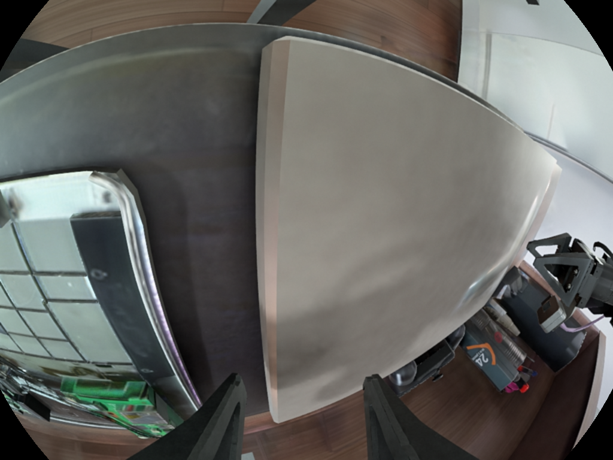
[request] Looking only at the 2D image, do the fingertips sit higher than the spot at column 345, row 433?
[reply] Yes
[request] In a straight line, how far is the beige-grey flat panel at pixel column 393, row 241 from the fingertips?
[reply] Roughly 7.2 cm
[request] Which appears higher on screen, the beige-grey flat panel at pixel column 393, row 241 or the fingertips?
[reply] The beige-grey flat panel at pixel column 393, row 241
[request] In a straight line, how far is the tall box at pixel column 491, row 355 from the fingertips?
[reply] Roughly 35.8 cm
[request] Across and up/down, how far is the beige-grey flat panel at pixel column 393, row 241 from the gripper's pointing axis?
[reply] Right 3.3 cm; up 6.1 cm
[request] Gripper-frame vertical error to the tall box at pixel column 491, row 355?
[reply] Down 17.8 cm
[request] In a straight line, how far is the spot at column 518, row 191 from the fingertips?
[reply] Roughly 19.5 cm
